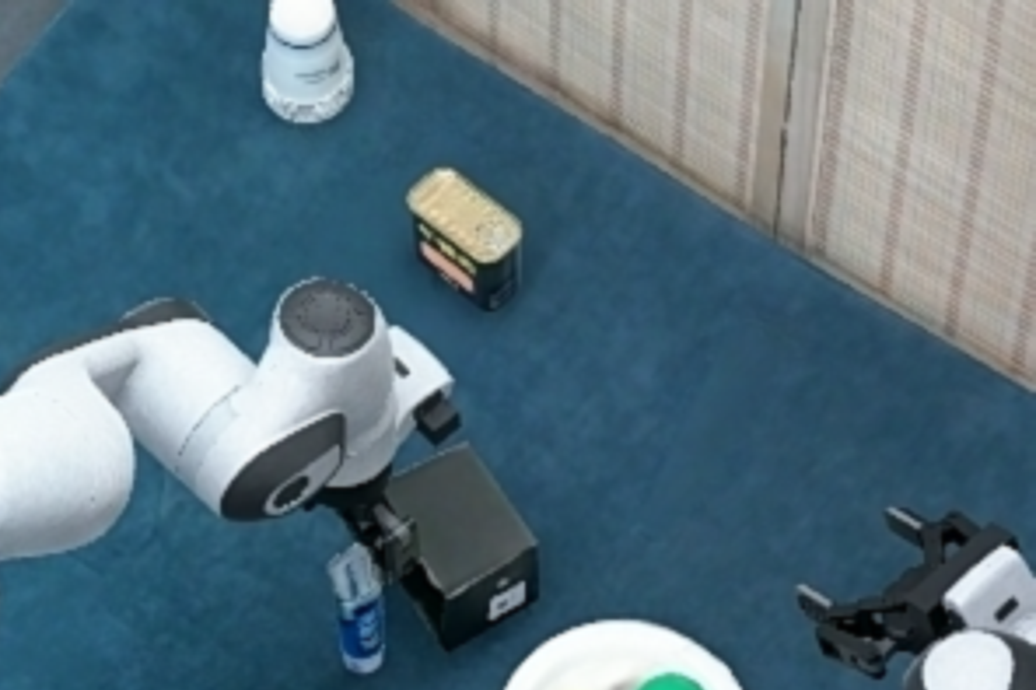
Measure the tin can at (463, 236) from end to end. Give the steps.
Real size ≈ 11.7 cm
Endpoints: (410, 193), (521, 282)
Size in the image = √((521 − 410)² + (282 − 193)²) = 142 px
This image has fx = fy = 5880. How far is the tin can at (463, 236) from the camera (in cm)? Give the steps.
Distance from the camera = focal length × real size ÷ size in the image = 5880 × 11.7 ÷ 142 = 484.5 cm
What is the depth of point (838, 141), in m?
4.622
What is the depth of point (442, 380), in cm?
426.4
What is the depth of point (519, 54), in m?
4.869
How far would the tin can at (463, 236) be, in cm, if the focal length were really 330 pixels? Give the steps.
Distance from the camera = focal length × real size ÷ size in the image = 330 × 11.7 ÷ 142 = 27.2 cm
